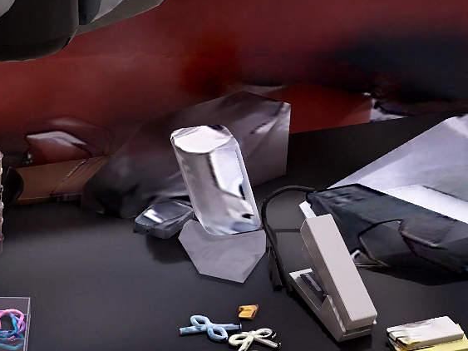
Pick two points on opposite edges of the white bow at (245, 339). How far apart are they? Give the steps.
Physical size ≈ 4.9 cm
Endpoints: (228, 340), (273, 338)
Size in pixels = sqrt((273 - 228)^2 + (340 - 338)^2) = 45 px
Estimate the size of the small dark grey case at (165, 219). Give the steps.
Physical size ≈ 6.5 cm
Endpoints: (134, 219), (188, 219)
Size in pixels = 188 - 134 = 54 px
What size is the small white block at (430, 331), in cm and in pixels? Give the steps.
Physical size ≈ 7.5 cm
Endpoints: (391, 339), (458, 326)
Size in pixels = sqrt((458 - 391)^2 + (339 - 326)^2) = 68 px
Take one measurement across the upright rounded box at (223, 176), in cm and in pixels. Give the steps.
Physical size ≈ 7.3 cm
Endpoints: (187, 189), (245, 170)
Size in pixels = sqrt((245 - 187)^2 + (189 - 170)^2) = 61 px
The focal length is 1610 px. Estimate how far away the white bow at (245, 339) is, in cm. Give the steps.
Depth = focal length * physical size / size in pixels = 1610 * 4.9 / 45 = 175.3 cm
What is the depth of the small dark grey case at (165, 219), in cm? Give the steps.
Depth = focal length * physical size / size in pixels = 1610 * 6.5 / 54 = 193.8 cm
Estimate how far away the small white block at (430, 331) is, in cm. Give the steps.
Depth = focal length * physical size / size in pixels = 1610 * 7.5 / 68 = 177.6 cm
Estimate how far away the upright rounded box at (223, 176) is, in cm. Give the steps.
Depth = focal length * physical size / size in pixels = 1610 * 7.3 / 61 = 192.7 cm
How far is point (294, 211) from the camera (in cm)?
193.4
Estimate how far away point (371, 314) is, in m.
1.696
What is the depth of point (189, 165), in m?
1.788
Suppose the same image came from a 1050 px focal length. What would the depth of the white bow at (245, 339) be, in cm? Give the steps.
Depth = focal length * physical size / size in pixels = 1050 * 4.9 / 45 = 114.3 cm
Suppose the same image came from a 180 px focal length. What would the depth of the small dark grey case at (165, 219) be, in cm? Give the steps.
Depth = focal length * physical size / size in pixels = 180 * 6.5 / 54 = 21.7 cm
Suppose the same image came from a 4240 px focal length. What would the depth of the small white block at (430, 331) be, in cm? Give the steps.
Depth = focal length * physical size / size in pixels = 4240 * 7.5 / 68 = 467.6 cm
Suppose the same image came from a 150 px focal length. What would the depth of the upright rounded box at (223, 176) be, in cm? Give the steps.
Depth = focal length * physical size / size in pixels = 150 * 7.3 / 61 = 18.0 cm
